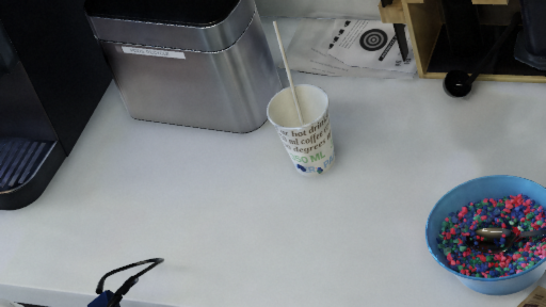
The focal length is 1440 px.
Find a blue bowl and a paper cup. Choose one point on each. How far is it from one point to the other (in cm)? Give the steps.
Blue bowl: pixel (507, 186), depth ≈ 187.4 cm
Paper cup: pixel (316, 132), depth ≈ 197.9 cm
Gap across the image ≈ 25.5 cm
Depth gap = 197.9 - 187.4 = 10.5 cm
Total distance = √(gap across the image² + depth gap²) = √(25.5² + 10.5²) = 27.6 cm
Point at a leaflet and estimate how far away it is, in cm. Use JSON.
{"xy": [314, 31], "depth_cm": 227.1}
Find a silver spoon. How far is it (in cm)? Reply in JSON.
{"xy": [490, 245], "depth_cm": 184.4}
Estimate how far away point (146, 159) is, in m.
2.16
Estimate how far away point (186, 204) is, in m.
2.07
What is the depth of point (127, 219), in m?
2.08
